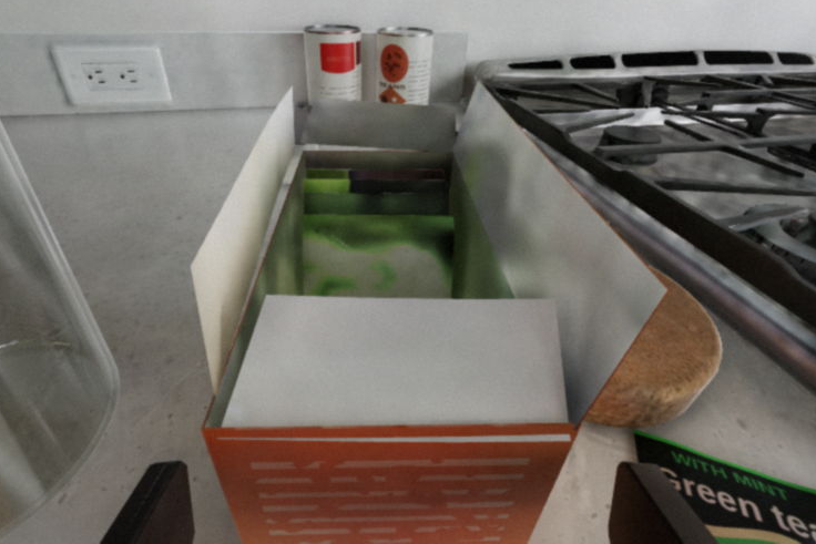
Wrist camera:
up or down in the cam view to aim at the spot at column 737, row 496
Down
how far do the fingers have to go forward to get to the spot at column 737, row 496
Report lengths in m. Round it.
~0.05 m
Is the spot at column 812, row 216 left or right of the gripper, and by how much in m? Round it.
Right by 0.34 m
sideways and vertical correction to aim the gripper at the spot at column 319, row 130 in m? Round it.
Left by 0.03 m and up by 0.07 m
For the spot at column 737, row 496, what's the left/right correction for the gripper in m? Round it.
Right by 0.14 m
